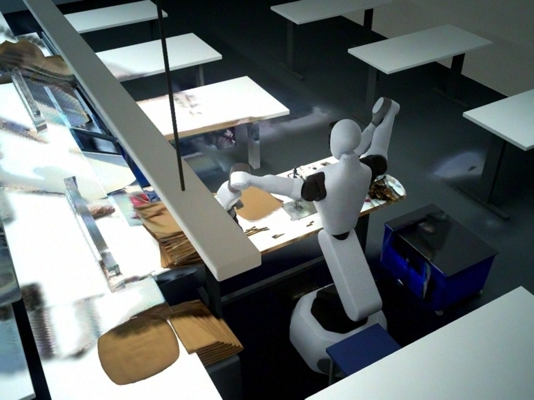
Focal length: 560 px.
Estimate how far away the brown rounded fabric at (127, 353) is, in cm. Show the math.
Physical size ≈ 34.4 cm
Opposite edges: (101, 367), (173, 331)
Apparent size = sqrt((173 - 101)^2 + (367 - 331)^2) = 80 px
Depth = focal length * physical size / apparent size = 560 * 34.4 / 80 = 240.8 cm
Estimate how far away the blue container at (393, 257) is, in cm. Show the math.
Physical size ≈ 68.4 cm
Opposite edges: (380, 260), (482, 289)
Apparent size = sqrt((482 - 380)^2 + (289 - 260)^2) = 106 px
Depth = focal length * physical size / apparent size = 560 * 68.4 / 106 = 361.4 cm
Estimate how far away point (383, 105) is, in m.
2.932
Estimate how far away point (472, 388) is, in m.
2.362
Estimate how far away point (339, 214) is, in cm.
280.9
